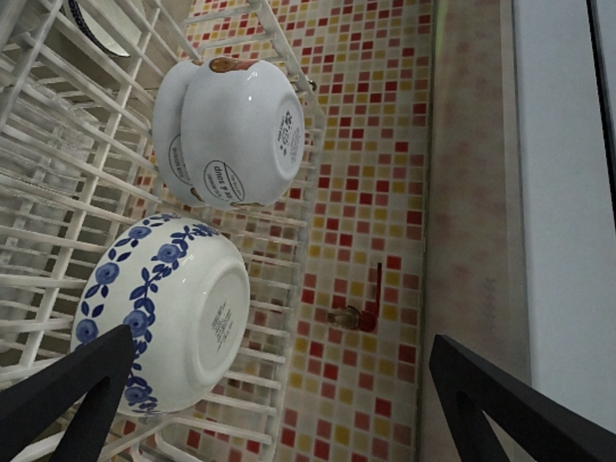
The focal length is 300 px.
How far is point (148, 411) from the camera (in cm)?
19.8
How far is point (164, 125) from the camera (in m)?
0.236
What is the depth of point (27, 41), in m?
0.157
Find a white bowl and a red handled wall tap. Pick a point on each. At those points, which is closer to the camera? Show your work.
White bowl: at (265, 129), depth: about 22.7 cm
Red handled wall tap: at (343, 318), depth: about 40.6 cm
Compare the depths: 22.7 < 40.6
Closer to the camera: white bowl
